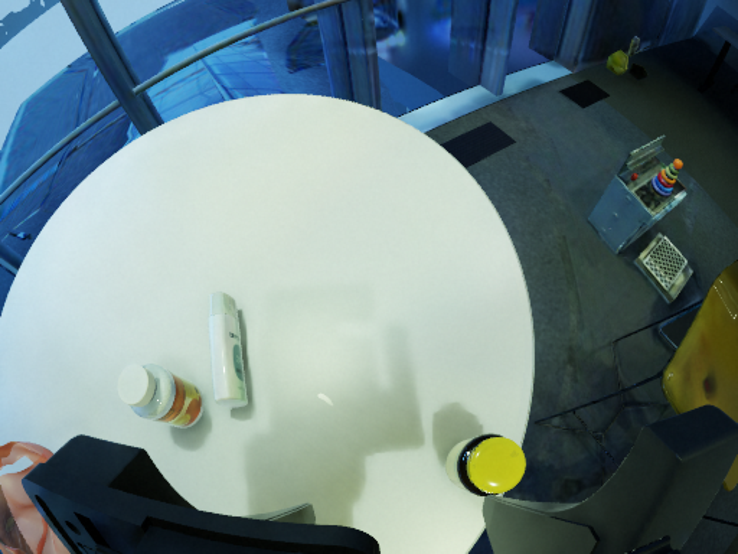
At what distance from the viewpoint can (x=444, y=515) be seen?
28.3 cm

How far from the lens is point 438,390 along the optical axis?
345mm

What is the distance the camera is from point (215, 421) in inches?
13.55

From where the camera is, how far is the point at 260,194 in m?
0.50

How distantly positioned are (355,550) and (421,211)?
0.44 metres

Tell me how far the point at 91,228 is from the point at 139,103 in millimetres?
824

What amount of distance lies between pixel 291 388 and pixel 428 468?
0.16m

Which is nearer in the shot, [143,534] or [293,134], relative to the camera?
[143,534]

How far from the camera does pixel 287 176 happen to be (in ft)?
1.66

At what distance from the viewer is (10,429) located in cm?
33.6

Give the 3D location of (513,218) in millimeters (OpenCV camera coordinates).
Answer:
(722, -291, 1692)

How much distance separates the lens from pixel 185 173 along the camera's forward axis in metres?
0.54

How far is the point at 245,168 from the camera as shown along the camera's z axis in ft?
1.73

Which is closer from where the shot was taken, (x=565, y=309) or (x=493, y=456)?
(x=493, y=456)

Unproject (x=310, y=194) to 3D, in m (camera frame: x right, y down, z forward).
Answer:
(-0.080, -0.114, 0.485)

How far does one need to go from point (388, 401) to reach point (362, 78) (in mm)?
1644

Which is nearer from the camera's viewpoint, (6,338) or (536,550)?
(536,550)
